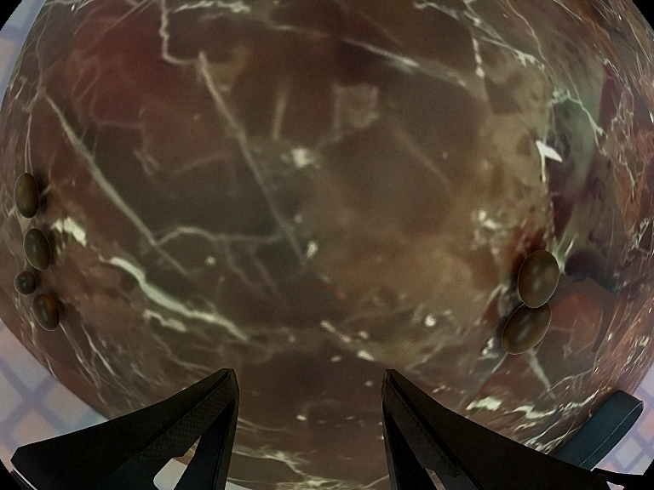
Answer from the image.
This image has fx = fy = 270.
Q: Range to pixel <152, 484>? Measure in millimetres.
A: 32 mm
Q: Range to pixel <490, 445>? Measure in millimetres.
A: 35 mm
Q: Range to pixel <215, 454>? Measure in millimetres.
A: 63 mm
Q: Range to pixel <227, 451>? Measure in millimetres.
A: 68 mm
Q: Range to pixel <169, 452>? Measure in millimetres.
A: 38 mm
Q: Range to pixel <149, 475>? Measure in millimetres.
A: 32 mm
